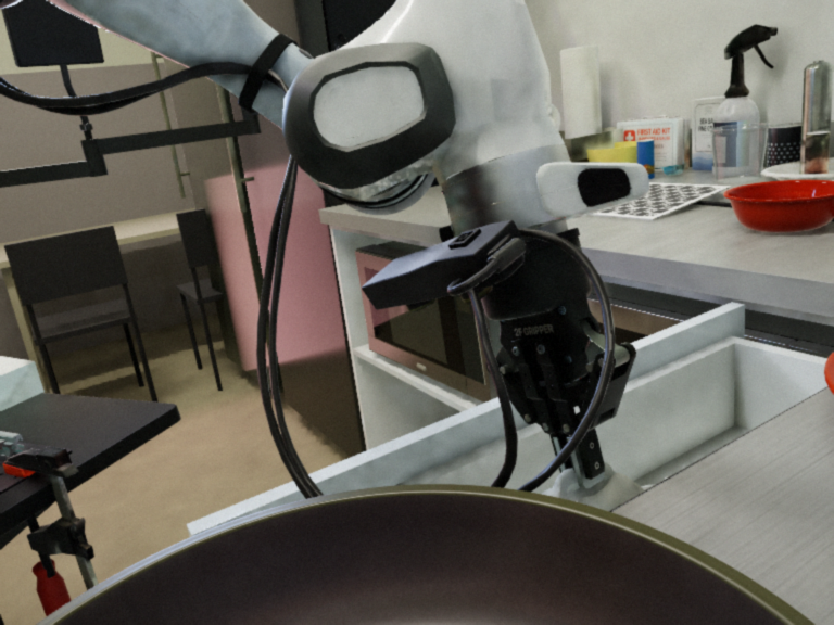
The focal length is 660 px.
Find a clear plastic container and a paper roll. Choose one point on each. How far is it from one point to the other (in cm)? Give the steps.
Clear plastic container: at (742, 143), depth ≈ 133.5 cm
Paper roll: at (581, 116), depth ≈ 182.1 cm
Gap across the image ≈ 28.5 cm
Depth gap = 182.1 - 133.5 = 48.6 cm
Total distance = √(gap across the image² + depth gap²) = √(28.5² + 48.6²) = 56.3 cm
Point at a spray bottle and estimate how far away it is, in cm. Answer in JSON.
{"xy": [742, 113], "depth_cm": 143.2}
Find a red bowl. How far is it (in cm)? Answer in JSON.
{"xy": [773, 205], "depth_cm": 90.5}
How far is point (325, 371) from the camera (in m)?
2.209
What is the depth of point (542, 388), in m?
0.460
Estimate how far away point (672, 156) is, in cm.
164.4
